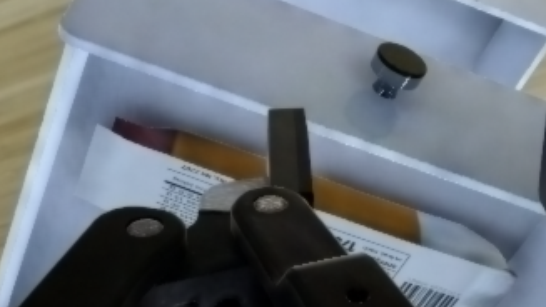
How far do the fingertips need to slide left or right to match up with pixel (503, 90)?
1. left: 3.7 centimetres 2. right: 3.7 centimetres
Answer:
2.
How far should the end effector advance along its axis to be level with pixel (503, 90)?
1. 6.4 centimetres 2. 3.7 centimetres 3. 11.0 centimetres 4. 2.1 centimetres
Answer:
1.
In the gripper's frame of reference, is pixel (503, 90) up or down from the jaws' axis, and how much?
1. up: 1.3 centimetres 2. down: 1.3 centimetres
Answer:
2.
